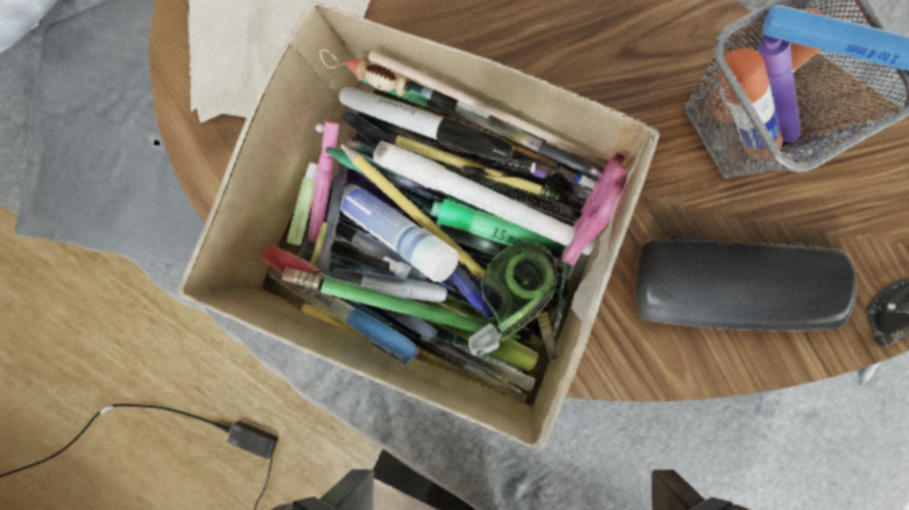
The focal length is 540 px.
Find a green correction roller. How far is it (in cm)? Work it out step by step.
Location: (527, 286)
Opposite edges: (488, 307), (554, 257)
Span in the image = √((554 - 488)² + (307 - 257)²) = 83 px
True span ≈ 5.7 cm
Distance = focal length × true span / span in the image = 540 × 5.7 / 83 = 37.1 cm
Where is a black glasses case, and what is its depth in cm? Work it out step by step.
Location: (729, 289)
Opposite edges: (633, 279), (856, 291)
Span in the image = √((856 - 633)² + (291 - 279)²) = 223 px
True span ≈ 15.9 cm
Distance = focal length × true span / span in the image = 540 × 15.9 / 223 = 38.5 cm
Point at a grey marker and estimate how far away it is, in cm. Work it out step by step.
Location: (377, 283)
Opposite edges: (362, 280), (445, 295)
Span in the image = √((445 - 362)² + (295 - 280)²) = 84 px
True span ≈ 5.4 cm
Distance = focal length × true span / span in the image = 540 × 5.4 / 84 = 34.7 cm
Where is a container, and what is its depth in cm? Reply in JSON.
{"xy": [794, 153], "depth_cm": 37.5}
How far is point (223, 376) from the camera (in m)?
1.347
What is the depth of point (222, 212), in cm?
32.9
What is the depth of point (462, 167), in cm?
36.6
